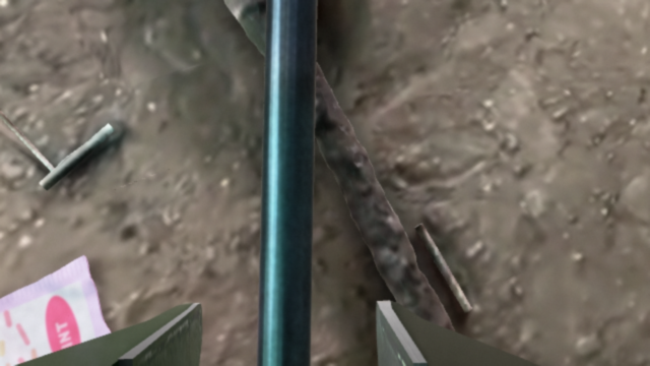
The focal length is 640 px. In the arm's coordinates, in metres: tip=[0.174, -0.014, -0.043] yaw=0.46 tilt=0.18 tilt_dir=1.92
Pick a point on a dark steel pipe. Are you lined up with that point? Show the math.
Dark steel pipe: pixel (286, 137)
Spot straight below the gripper: (294, 338)
Offset right in the image ≈ -0.003 m
Offset up in the image ≈ 0.068 m
Image right, in the arm's axes = (cos(yaw), sin(yaw)) = (cos(0.46), sin(0.46)) = (0.896, 0.444)
Image up, in the arm's axes = (-sin(yaw), cos(yaw)) = (-0.444, 0.896)
Move = offset right × image right + offset up × image up = -0.003 × (0.896, 0.444) + 0.068 × (-0.444, 0.896) = (-0.033, 0.060) m
Goal = tip + move = (0.174, -0.014) + (-0.033, 0.060) = (0.141, 0.046) m
Length of the move = √((-0.033)² + 0.060²) = 0.068 m
Lined up (within 0.02 m)? 0.068 ≥ 0.02, so no
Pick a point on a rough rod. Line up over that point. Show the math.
Rough rod: pixel (343, 147)
Spot straight below the gripper: (294, 338)
Offset right in the image ≈ 0.018 m
Offset up in the image ≈ 0.069 m
Image right, in the arm's axes = (cos(yaw), sin(yaw)) = (cos(0.46), sin(0.46)) = (0.896, 0.444)
Image up, in the arm's axes = (-sin(yaw), cos(yaw)) = (-0.444, 0.896)
Move = offset right × image right + offset up × image up = 0.018 × (0.896, 0.444) + 0.069 × (-0.444, 0.896) = (-0.015, 0.070) m
Goal = tip + move = (0.174, -0.014) + (-0.015, 0.070) = (0.159, 0.056) m
Length of the move = √((-0.015)² + 0.070²) = 0.072 m
Lined up to begin with (within 0.02 m)? 0.072 ≥ 0.02, so no
